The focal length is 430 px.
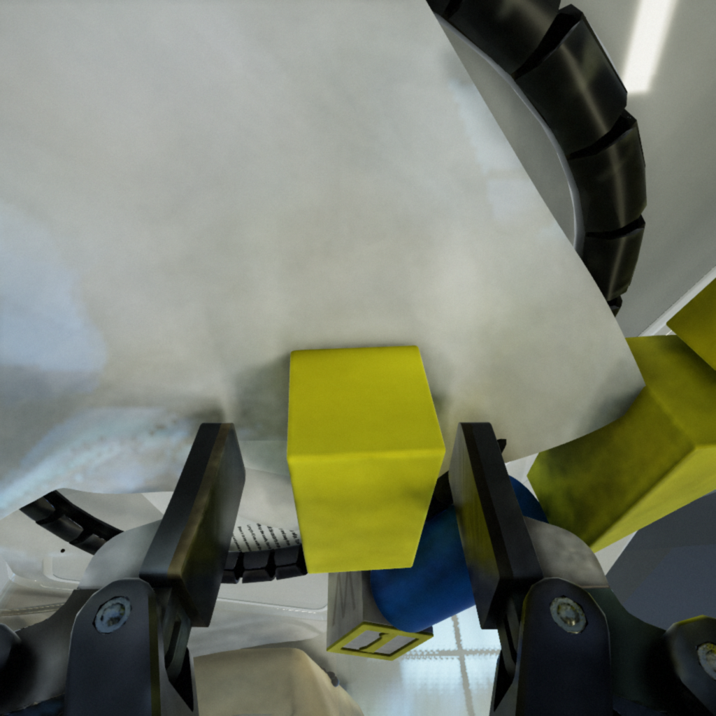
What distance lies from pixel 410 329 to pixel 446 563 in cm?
7.4

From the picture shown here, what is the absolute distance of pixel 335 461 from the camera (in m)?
0.08

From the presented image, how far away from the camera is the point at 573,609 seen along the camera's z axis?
2.53 inches

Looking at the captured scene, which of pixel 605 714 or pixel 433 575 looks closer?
pixel 605 714

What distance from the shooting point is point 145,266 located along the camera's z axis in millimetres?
69

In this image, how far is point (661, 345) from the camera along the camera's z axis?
9.8 centimetres

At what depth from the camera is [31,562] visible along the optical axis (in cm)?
17.5

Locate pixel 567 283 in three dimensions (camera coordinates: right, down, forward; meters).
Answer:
(0.037, -0.013, 0.077)

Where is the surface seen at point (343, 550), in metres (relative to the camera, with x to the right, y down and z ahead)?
(-0.004, 0.049, 0.109)

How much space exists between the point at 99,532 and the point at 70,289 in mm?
117

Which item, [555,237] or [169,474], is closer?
[555,237]

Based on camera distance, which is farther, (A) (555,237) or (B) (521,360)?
(B) (521,360)

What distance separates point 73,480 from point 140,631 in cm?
5.7

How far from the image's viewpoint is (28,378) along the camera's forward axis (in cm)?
7.1

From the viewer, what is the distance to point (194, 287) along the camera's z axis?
0.250 ft

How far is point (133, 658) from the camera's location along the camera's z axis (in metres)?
0.06

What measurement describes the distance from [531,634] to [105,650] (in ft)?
0.20
